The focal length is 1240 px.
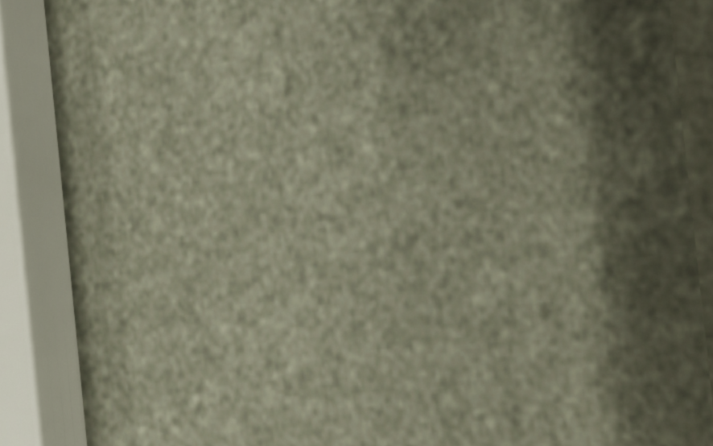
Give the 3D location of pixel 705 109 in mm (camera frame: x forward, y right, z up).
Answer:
(783, 223, 72)

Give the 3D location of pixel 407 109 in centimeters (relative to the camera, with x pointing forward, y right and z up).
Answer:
(86.3, 3.6, 8.0)

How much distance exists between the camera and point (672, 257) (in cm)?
79.5

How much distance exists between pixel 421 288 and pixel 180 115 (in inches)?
9.05

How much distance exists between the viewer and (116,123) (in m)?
0.959

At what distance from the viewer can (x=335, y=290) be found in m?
0.891

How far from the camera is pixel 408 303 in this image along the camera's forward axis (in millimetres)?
869

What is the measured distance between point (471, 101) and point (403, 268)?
126mm

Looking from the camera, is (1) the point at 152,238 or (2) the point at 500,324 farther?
(1) the point at 152,238

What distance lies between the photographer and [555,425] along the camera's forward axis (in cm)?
83.1

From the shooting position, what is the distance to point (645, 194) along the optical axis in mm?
800

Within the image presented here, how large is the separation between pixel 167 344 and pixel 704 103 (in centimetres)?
43.6

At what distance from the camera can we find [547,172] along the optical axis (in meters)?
0.826

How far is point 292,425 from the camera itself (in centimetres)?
91.0

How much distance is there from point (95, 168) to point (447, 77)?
29.6 cm

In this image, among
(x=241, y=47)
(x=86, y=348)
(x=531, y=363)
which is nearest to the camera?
(x=531, y=363)

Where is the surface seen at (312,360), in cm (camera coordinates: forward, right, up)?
(90.1, -3.2, -9.9)

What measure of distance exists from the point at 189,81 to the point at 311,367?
0.232 metres

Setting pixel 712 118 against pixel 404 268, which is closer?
pixel 712 118

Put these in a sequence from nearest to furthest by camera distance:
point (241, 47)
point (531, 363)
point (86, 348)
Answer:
point (531, 363) → point (241, 47) → point (86, 348)

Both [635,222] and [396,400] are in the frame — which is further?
[396,400]

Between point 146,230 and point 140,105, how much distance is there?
0.096m

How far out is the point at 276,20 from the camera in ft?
2.956
